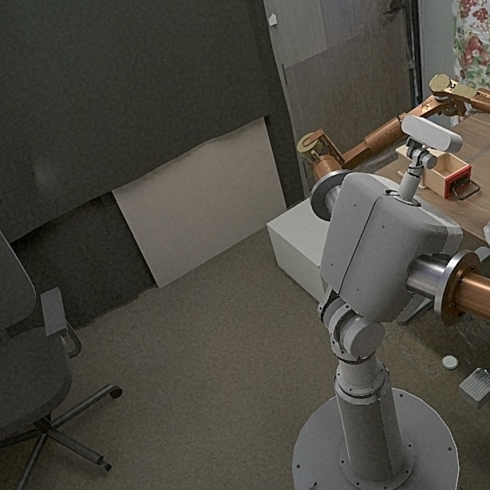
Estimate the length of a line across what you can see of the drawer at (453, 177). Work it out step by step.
Actual span ≈ 15.5 cm
Edge pixels: (433, 190), (471, 166)
Span in pixels = √((471 - 433)² + (190 - 166)²) = 45 px
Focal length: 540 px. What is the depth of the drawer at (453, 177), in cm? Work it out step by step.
Distance from the camera = focal length · actual span / span in pixels = 540 · 15.5 / 45 = 186.0 cm
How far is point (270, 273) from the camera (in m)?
3.07
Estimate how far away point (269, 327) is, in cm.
275.1
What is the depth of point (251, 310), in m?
2.86
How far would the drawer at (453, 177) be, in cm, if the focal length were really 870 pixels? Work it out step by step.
Distance from the camera = focal length · actual span / span in pixels = 870 · 15.5 / 45 = 299.7 cm
